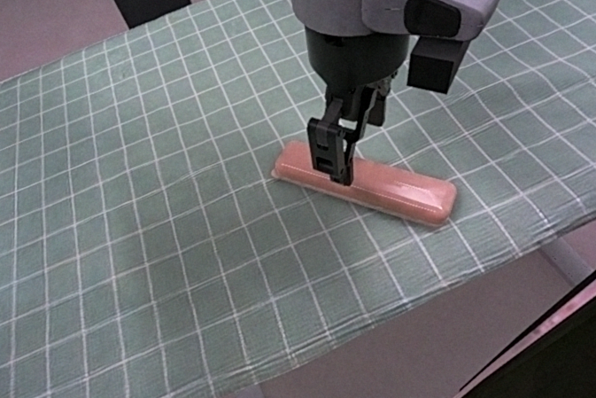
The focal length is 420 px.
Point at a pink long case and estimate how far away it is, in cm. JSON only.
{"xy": [296, 165], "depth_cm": 46.3}
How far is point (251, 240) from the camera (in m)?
0.450
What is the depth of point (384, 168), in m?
0.438
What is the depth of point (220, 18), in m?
0.689
